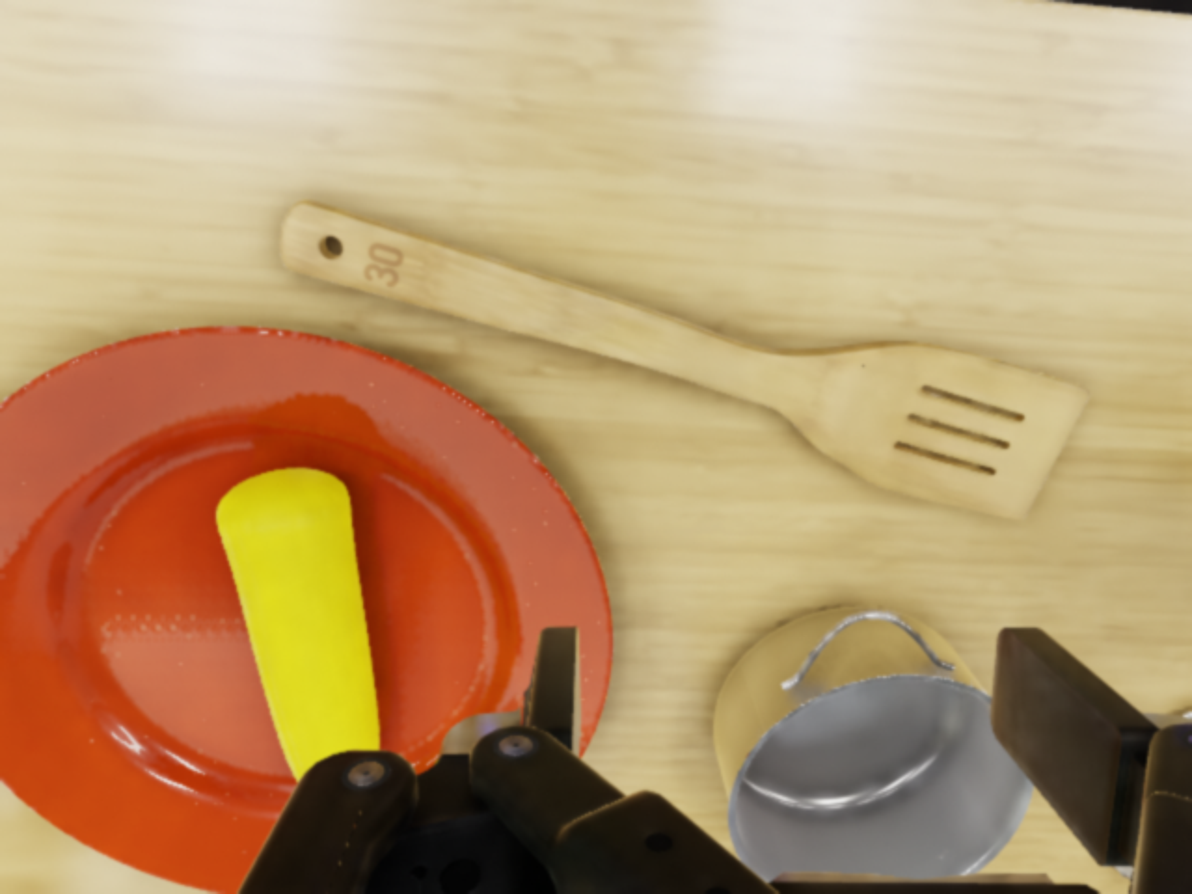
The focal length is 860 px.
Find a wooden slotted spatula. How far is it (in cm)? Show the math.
Position in the image: (837, 412)
Endpoints: (344, 286), (1061, 452)
Apparent span = √((1061 - 344)² + (452 - 286)²) = 736 px
Actual span ≈ 27.7 cm
Distance = focal length × actual span / apparent span = 860 × 27.7 / 736 = 32.4 cm
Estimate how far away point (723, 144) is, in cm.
28.9
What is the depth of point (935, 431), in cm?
32.8
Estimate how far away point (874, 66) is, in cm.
28.3
